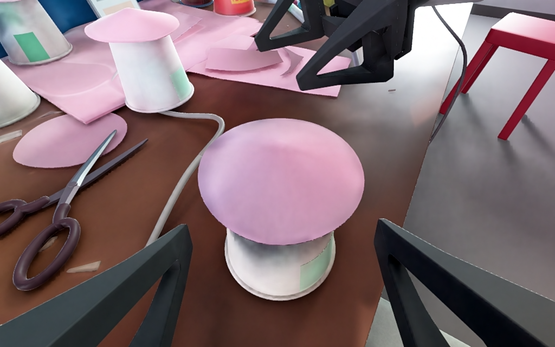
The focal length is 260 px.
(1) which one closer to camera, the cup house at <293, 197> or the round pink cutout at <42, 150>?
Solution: The cup house
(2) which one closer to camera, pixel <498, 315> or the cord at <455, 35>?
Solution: Pixel <498, 315>
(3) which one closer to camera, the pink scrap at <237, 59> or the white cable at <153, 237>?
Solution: The white cable
